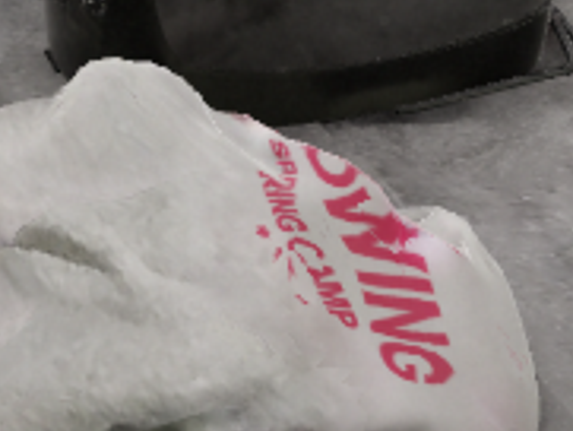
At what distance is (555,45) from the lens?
230.5cm

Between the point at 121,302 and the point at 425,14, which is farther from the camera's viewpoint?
the point at 425,14

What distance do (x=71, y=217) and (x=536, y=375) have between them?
29.1 centimetres

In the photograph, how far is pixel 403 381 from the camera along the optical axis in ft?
6.262

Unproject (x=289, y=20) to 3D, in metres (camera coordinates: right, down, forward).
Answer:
(0.002, -0.102, 2.178)

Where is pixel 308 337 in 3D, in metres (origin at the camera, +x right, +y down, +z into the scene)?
(0.010, 0.055, 1.875)

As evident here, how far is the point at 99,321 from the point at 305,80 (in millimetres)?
383

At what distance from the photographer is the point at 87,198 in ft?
6.195

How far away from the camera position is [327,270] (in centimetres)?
191.0

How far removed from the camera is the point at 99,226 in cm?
187.2

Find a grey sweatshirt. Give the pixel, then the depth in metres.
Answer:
[99,255], 1.862 metres

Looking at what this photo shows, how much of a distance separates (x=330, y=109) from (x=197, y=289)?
384 mm

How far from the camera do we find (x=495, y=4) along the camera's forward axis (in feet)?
7.318

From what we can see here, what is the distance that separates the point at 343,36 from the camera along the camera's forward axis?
2.194 meters

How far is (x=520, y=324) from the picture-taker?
2.043 metres

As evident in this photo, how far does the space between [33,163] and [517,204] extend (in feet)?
1.213

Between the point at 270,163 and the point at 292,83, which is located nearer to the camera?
the point at 270,163
